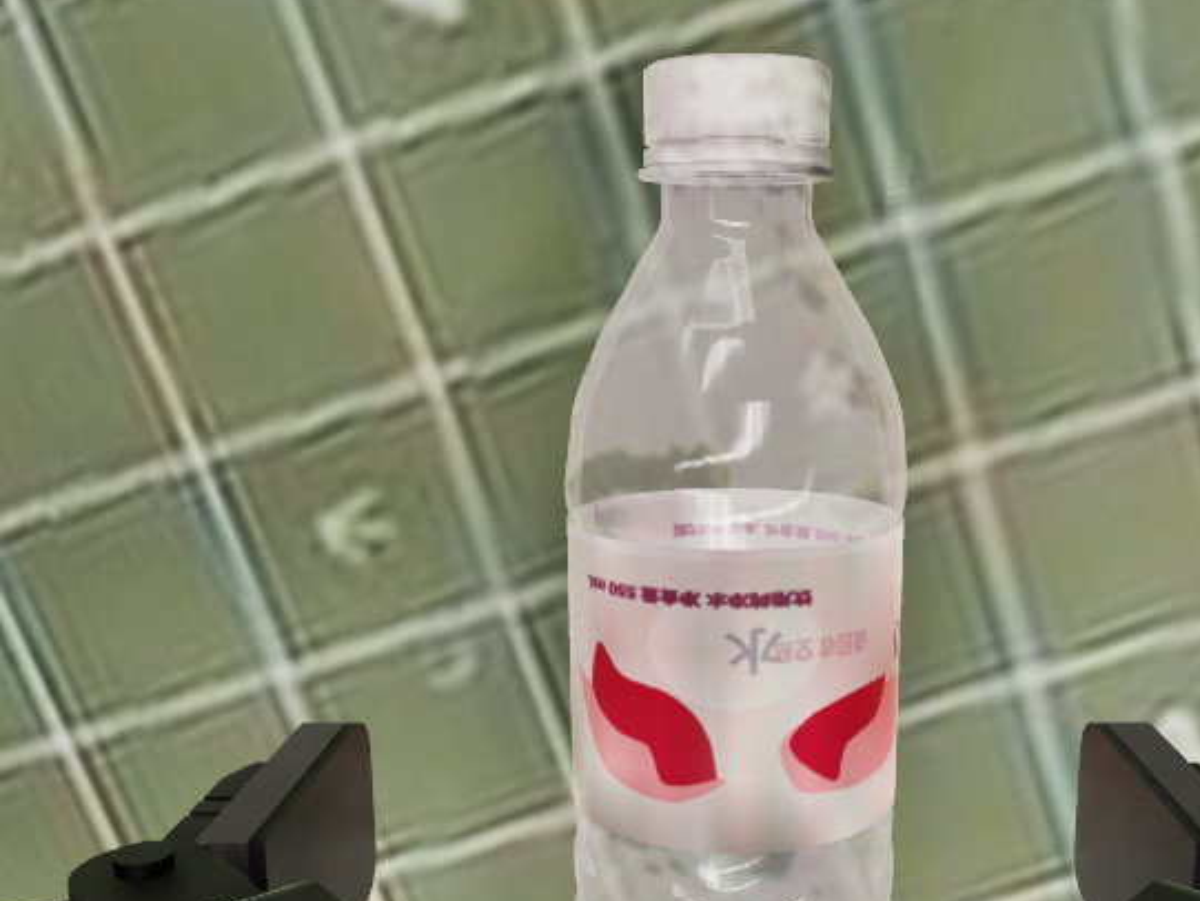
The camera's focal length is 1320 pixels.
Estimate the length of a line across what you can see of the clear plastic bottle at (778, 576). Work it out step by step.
Physical size ≈ 5.7 cm
Endpoints: (567, 576), (902, 576)
Size in pixels = 902 - 567 = 335 px
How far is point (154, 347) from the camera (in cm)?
25.9
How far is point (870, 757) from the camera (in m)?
0.224
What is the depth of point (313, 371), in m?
0.260
